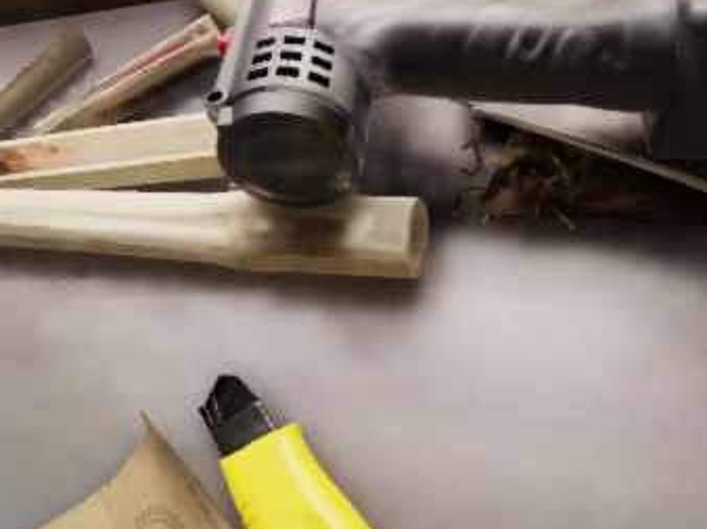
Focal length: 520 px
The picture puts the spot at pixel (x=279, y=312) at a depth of 22 cm.
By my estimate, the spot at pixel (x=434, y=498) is 17 cm from the camera.
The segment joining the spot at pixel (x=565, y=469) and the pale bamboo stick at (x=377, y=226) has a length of 10 cm.
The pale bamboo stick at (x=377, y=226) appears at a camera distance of 19 cm.
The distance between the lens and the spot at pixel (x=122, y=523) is 19 cm.
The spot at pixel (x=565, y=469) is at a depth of 16 cm.
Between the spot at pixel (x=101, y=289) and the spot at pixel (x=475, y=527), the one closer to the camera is the spot at pixel (x=475, y=527).
